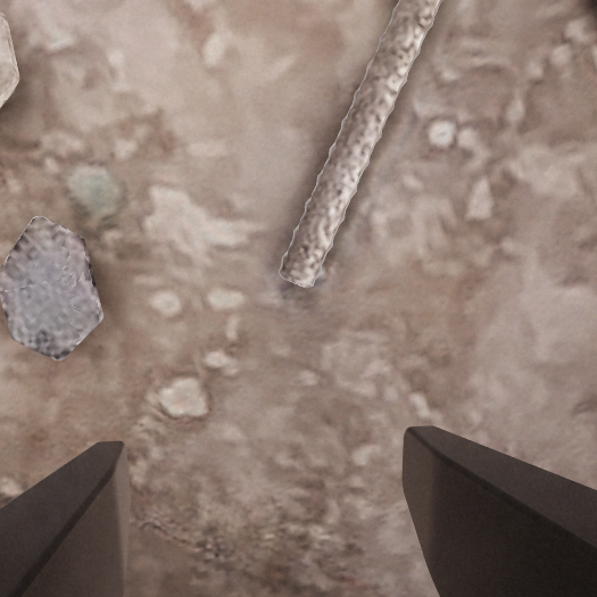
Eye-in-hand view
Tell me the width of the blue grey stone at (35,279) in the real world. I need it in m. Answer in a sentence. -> The width of the blue grey stone at (35,279) is 0.022m.
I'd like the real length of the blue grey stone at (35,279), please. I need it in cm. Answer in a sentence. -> In real life, the blue grey stone at (35,279) is about 3.3cm long.
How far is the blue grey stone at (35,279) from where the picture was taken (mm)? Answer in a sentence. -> The range from the camera to the blue grey stone at (35,279) is 171mm.
